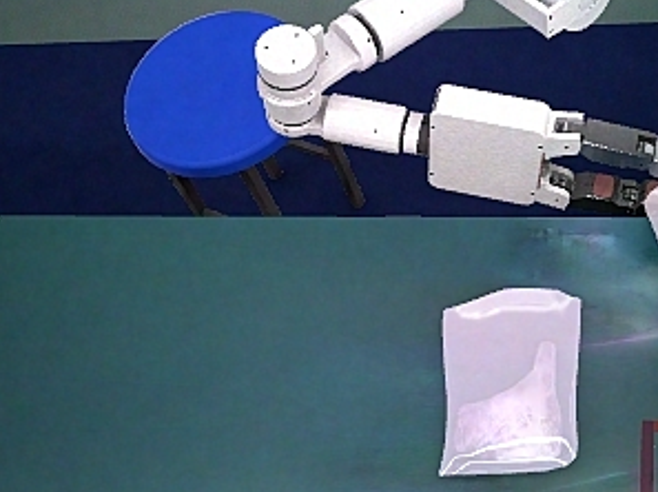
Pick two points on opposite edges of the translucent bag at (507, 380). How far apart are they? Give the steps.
True size ≈ 13.5 cm
Opposite edges: (445, 380), (575, 382)
Size in pixels = √((575 - 445)² + (382 - 380)²) = 130 px
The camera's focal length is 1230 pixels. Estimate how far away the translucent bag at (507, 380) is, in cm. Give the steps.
Distance from the camera = focal length · true size / size in pixels = 1230 · 13.5 / 130 = 127.7 cm
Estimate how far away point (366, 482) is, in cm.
125.8
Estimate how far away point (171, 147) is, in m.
1.931
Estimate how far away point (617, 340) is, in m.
1.288
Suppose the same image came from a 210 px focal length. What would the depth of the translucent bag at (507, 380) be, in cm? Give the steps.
Distance from the camera = focal length · true size / size in pixels = 210 · 13.5 / 130 = 21.8 cm
